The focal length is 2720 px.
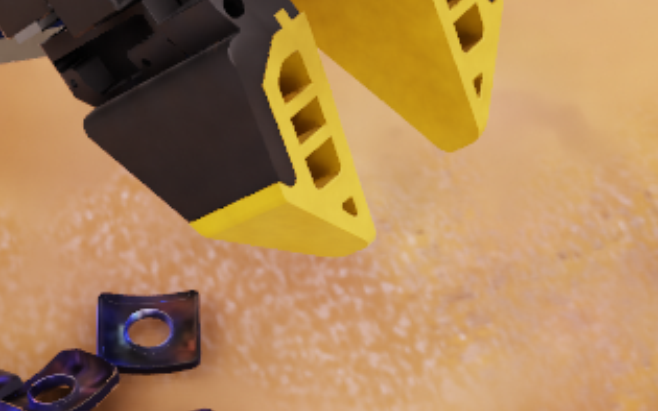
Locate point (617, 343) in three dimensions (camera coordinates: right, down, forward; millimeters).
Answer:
(77, 37, 731)

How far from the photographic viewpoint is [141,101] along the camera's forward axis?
62.9 centimetres

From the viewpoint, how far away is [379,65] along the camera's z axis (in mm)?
681

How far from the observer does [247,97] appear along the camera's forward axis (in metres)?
0.61

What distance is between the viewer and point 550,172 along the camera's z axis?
2.545 feet

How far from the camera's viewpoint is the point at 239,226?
63.5cm

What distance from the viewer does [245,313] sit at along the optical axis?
736mm

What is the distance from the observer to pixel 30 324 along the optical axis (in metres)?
0.73

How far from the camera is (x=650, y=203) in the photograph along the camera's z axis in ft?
2.52

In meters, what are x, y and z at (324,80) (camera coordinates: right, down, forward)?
(-0.001, -0.029, 0.627)

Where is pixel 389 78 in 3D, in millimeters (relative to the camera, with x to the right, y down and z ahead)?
(15, -32, 682)

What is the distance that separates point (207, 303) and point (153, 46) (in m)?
0.13

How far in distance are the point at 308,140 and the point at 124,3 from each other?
53 mm

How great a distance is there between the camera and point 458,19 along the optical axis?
678 mm
